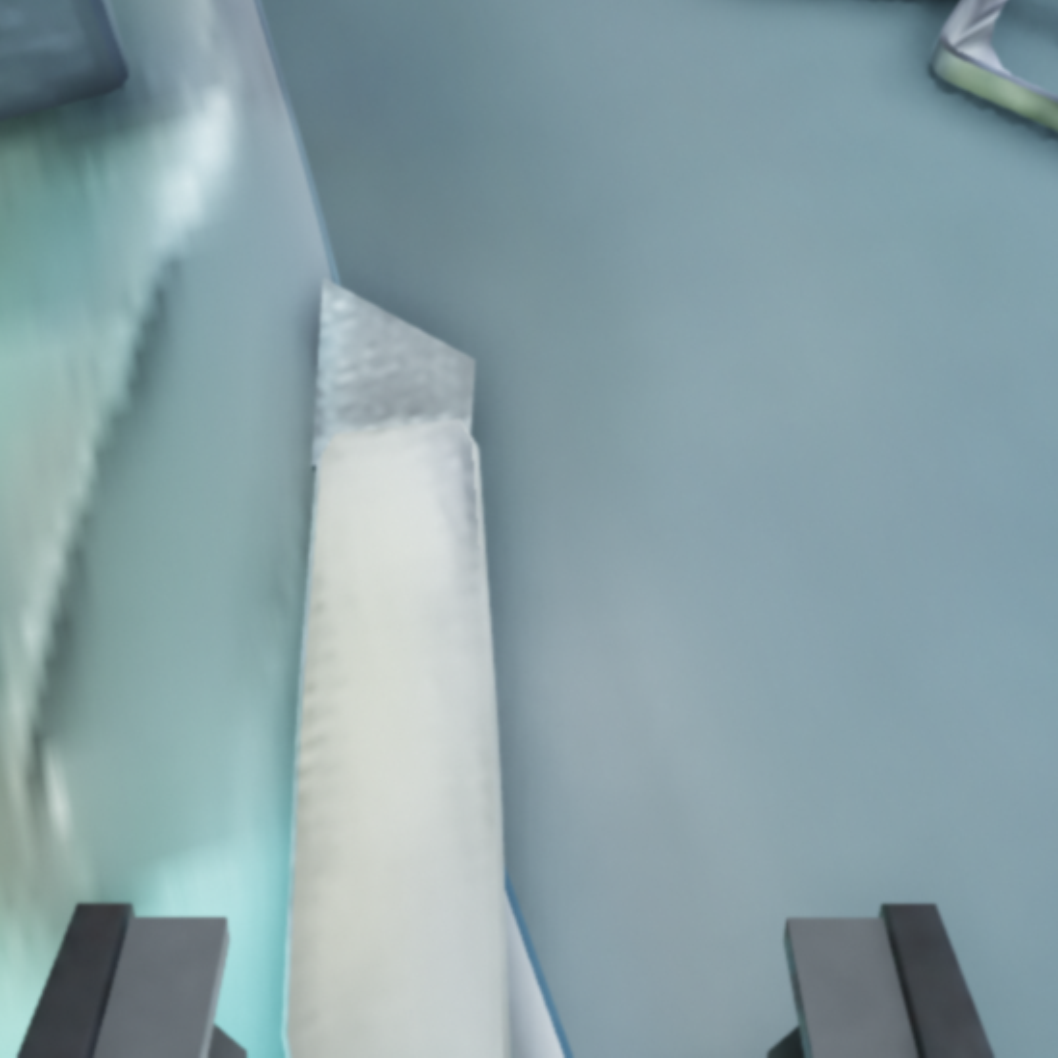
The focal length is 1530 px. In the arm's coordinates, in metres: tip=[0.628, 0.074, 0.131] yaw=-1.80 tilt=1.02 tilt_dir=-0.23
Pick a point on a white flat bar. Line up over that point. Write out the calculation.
White flat bar: pixel (394, 683)
Spot straight below the gripper: (510, 1029)
Offset right in the picture ≈ -0.013 m
Offset up in the picture ≈ 0.037 m
Picture right, in the arm's axes = (cos(yaw), sin(yaw)) = (cos(-1.80), sin(-1.80)) = (-0.227, -0.974)
Picture up, in the arm's axes = (-sin(yaw), cos(yaw)) = (0.974, -0.227)
Move = offset right × picture right + offset up × picture up = -0.013 × (-0.227, -0.974) + 0.037 × (0.974, -0.227) = (0.039, 0.004) m
Goal = tip + move = (0.628, 0.074) + (0.039, 0.004) = (0.667, 0.078) m
Length of the move = √(0.039² + 0.004²) = 0.039 m
Lined up before the move (within 0.02 m)? 0.039 ≥ 0.02, so no
